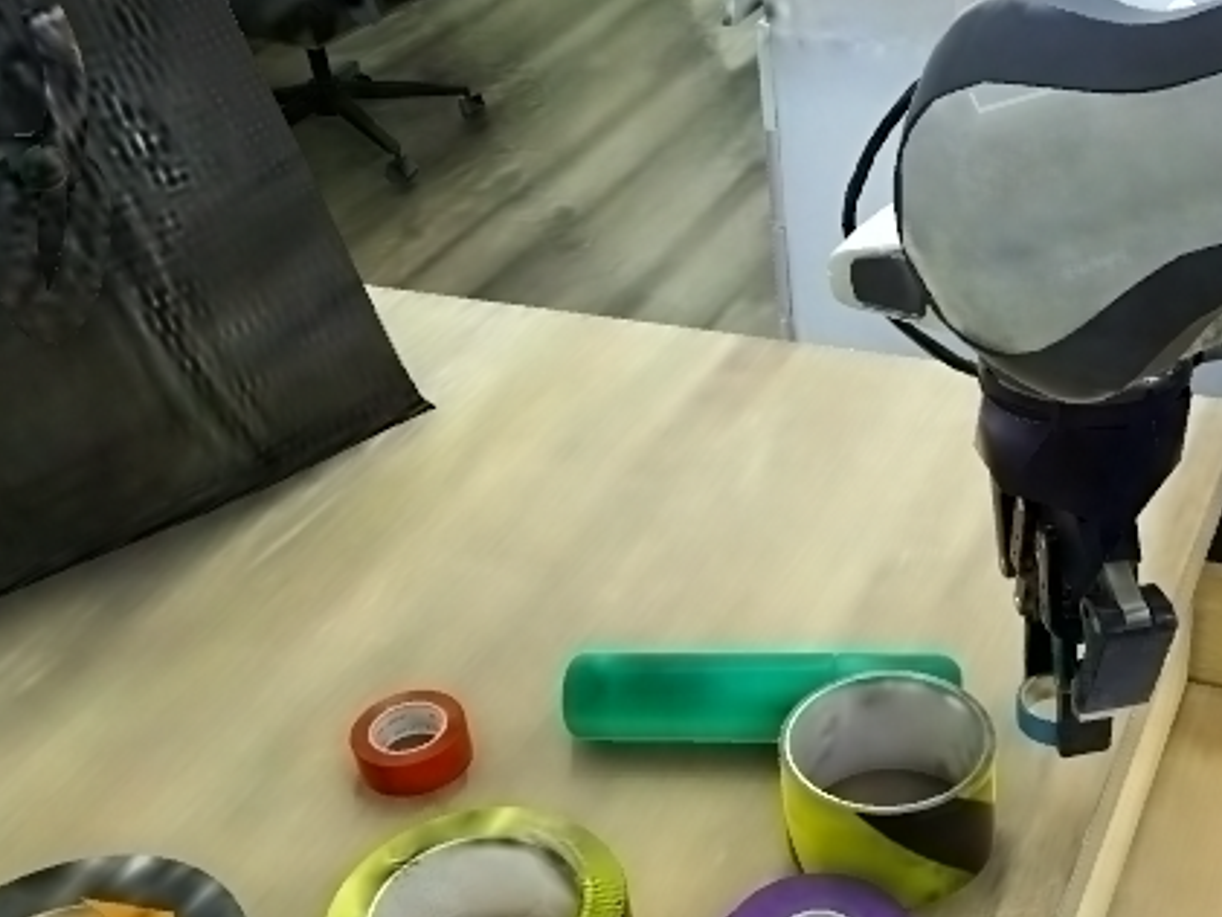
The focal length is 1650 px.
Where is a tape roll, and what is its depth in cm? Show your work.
Pixel: (915, 712)
Opposite edges: (784, 789), (994, 789)
Apparent span = 994 - 784 = 210 px
Actual span ≈ 8.2 cm
Distance from the camera = focal length × actual span / apparent span = 1650 × 8.2 / 210 = 64.4 cm
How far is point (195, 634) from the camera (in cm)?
83.3
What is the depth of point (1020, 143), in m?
0.371
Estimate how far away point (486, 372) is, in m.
1.029
